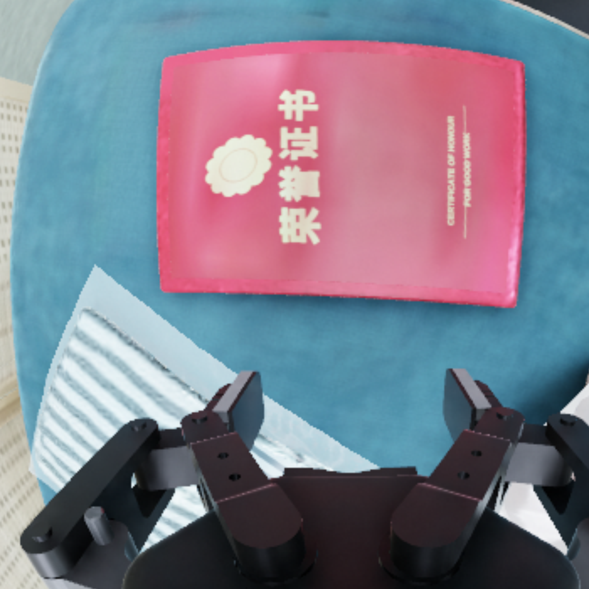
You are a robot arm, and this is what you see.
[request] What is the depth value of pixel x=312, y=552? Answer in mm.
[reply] ~57 millimeters
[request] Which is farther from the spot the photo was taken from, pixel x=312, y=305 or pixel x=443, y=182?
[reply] pixel x=312, y=305
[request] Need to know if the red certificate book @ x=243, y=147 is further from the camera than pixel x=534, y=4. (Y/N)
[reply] N
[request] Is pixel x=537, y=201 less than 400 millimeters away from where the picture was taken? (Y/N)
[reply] Y
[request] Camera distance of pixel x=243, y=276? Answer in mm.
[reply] ~236 millimeters
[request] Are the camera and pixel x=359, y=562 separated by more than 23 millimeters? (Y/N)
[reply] Y
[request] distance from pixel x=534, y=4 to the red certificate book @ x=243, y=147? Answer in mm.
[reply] ~457 millimeters
